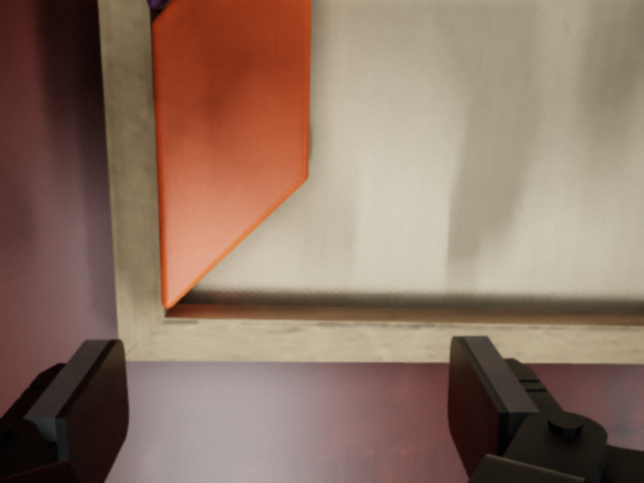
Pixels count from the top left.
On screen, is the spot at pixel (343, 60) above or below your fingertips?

Above.

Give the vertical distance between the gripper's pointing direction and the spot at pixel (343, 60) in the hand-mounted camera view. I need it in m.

Up: 0.065 m.

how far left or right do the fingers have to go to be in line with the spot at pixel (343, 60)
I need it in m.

Right: 0.013 m.

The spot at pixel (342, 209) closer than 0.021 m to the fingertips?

No.

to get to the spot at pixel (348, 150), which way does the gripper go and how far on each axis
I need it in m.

Right: 0.014 m, up: 0.045 m and forward: 0.029 m.

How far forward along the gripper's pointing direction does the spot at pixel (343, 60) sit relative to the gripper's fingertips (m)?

Approx. 0.028 m.

